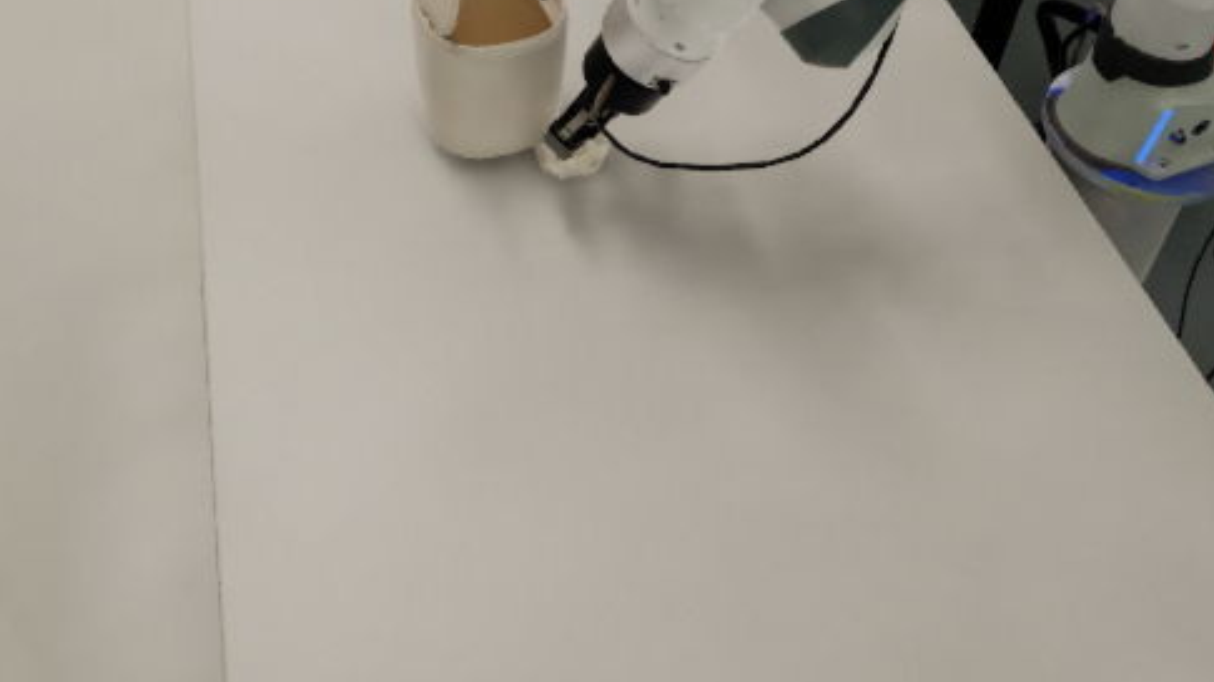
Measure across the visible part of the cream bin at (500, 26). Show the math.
Physical span ≈ 13.7 cm
Edges: (411, 23), (568, 23)
Apparent span = 568 - 411 = 157 px
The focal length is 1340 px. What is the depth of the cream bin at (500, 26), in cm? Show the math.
Depth = focal length · physical span / apparent span = 1340 · 13.7 / 157 = 116.9 cm
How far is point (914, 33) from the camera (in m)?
1.436
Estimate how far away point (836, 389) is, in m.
1.089
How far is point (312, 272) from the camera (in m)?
1.126
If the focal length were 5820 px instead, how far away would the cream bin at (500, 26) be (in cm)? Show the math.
Depth = focal length · physical span / apparent span = 5820 · 13.7 / 157 = 507.9 cm
